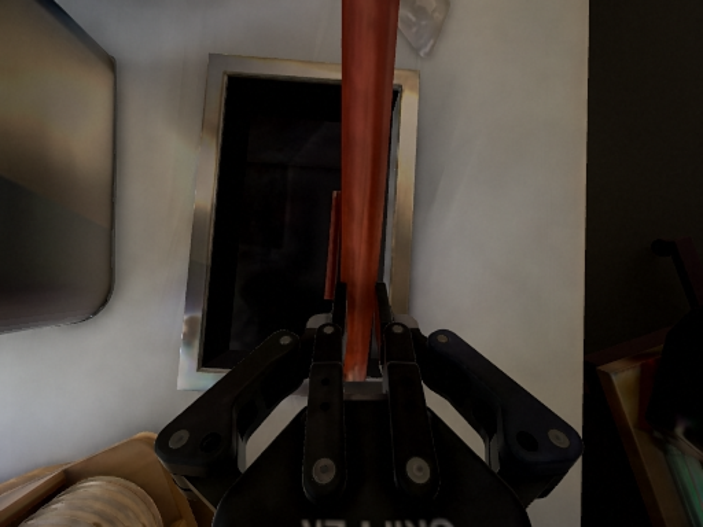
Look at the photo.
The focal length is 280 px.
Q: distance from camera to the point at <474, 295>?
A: 241 millimeters.
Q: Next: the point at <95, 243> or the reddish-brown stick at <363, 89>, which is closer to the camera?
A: The reddish-brown stick at <363, 89>.
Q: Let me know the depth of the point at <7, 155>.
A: 158 millimeters.
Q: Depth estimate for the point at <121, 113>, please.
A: 242 millimeters.
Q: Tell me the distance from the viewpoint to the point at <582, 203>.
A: 248 millimeters.
